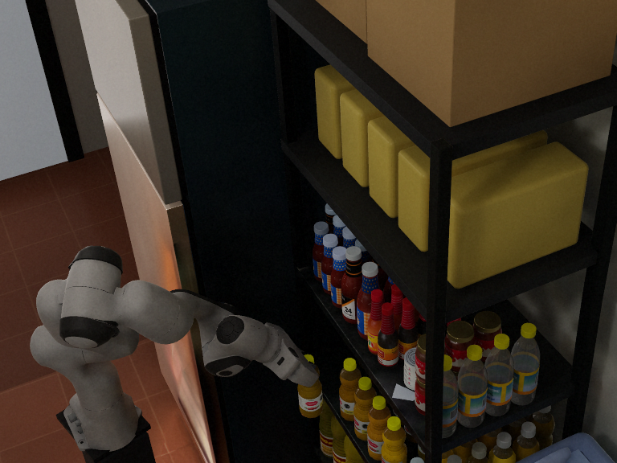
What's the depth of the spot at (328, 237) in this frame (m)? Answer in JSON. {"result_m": 2.23}
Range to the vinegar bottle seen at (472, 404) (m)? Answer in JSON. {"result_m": 1.91}
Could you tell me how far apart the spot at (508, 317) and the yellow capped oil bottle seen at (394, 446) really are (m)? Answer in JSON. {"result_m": 0.41}
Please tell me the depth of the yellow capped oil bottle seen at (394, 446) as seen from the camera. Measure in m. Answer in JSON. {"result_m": 2.22}
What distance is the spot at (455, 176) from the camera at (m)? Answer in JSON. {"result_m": 1.70}
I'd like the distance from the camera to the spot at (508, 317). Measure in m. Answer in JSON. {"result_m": 2.21}
